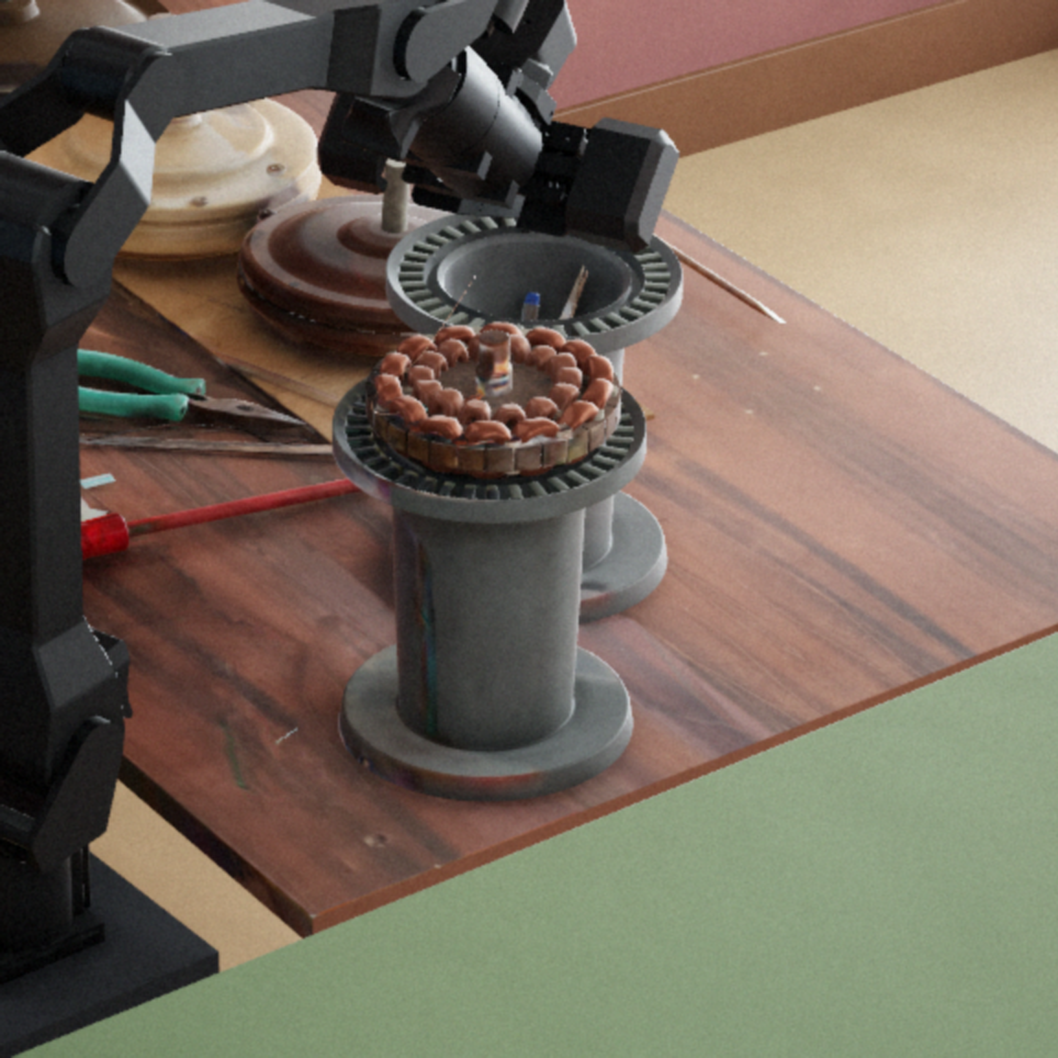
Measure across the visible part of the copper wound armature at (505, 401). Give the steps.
True size ≈ 12.6 cm
Endpoints: (365, 401), (620, 401)
Size in the image = 620 - 365 = 255 px
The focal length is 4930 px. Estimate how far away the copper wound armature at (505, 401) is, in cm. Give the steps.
Depth = focal length * true size / size in the image = 4930 * 12.6 / 255 = 243.6 cm
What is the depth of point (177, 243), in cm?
295.0
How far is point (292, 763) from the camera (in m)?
2.511
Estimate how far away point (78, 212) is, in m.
2.177
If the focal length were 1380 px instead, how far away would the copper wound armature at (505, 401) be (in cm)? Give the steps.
Depth = focal length * true size / size in the image = 1380 * 12.6 / 255 = 68.2 cm
